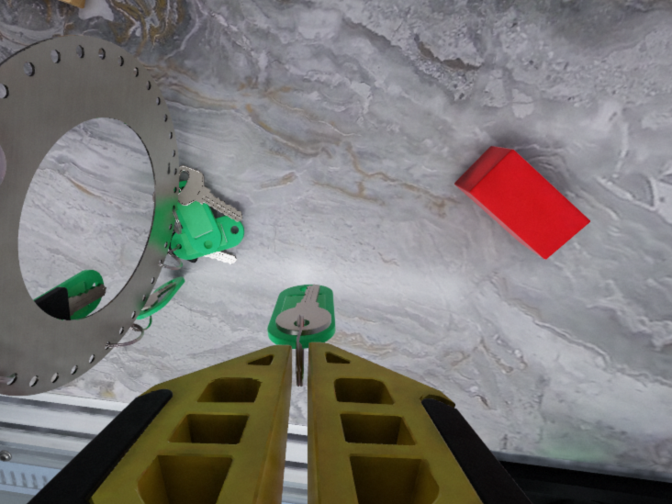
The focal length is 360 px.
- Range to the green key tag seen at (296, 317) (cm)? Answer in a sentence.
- The distance from the camera to the green key tag seen at (296, 317) is 11.5 cm.
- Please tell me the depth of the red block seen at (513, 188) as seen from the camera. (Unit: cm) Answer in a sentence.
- From where the picture was taken, the red block seen at (513, 188) is about 19.7 cm away.
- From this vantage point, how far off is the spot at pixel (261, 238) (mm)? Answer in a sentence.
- The estimated depth of the spot at pixel (261, 238) from the camera is 240 mm.
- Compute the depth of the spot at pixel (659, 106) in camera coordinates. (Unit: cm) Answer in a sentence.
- The distance from the camera to the spot at pixel (659, 106) is 21.0 cm.
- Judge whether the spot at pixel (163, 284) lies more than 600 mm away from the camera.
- no
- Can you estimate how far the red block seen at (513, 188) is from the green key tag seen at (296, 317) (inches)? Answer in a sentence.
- The green key tag seen at (296, 317) and the red block seen at (513, 188) sit about 5.7 in from each other.
